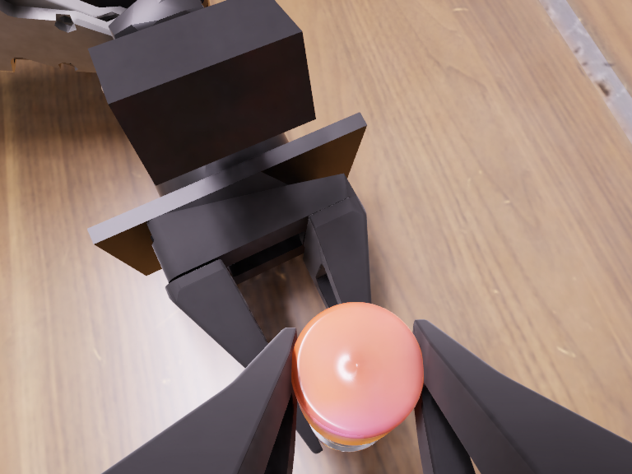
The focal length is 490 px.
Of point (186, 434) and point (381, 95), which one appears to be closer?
point (186, 434)

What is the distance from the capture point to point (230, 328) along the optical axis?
0.532 ft

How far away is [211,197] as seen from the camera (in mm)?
170

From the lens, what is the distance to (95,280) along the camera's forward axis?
253 mm

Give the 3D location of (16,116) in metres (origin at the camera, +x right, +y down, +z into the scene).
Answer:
(-0.174, -0.070, 0.293)

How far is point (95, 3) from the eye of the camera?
204 millimetres

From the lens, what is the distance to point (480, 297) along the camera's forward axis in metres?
0.247

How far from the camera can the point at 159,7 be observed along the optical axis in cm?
17.8

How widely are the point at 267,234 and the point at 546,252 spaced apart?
0.164 meters

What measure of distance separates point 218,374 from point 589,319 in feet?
0.604

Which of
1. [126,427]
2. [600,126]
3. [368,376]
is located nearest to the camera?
[368,376]

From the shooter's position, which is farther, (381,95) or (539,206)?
(381,95)

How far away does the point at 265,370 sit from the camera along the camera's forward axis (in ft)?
0.273

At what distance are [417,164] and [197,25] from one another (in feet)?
0.615

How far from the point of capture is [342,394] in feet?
0.308

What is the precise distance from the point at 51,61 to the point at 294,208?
131mm

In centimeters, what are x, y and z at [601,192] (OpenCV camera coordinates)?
(15.9, -2.5, 26.9)
